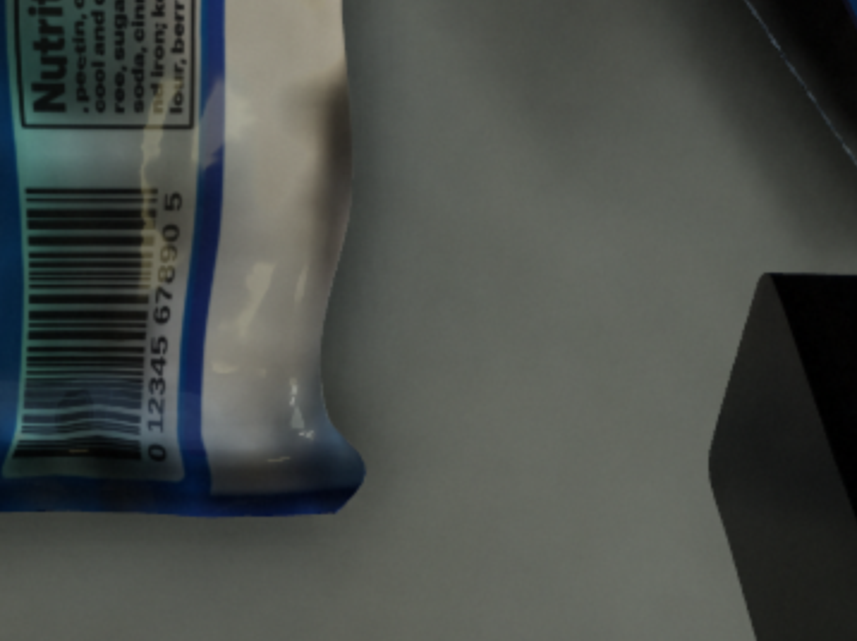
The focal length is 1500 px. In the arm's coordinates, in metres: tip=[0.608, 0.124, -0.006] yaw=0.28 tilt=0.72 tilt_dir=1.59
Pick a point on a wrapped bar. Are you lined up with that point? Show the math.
Wrapped bar: at (142, 376)
Where the gripper would land if lowered vertically: (138, 253)
Offset right in the picture ≈ 0.000 m
Offset up in the picture ≈ -0.014 m
Picture right, in the arm's axes = (cos(yaw), sin(yaw)) = (cos(0.28), sin(0.28)) = (0.961, 0.276)
Picture up, in the arm's axes = (-sin(yaw), cos(yaw)) = (-0.276, 0.961)
Move = offset right · picture right + offset up · picture up = 0.000 · (0.961, 0.276) + (-0.014) · (-0.276, 0.961) = (0.004, -0.013) m
Goal = tip + move = (0.608, 0.124) + (0.004, -0.013) = (0.612, 0.111) m
Length of the move = √(0.004² + (-0.013)²) = 0.014 m
Lined up (within 0.02 m)? 0.014 < 0.02, so yes
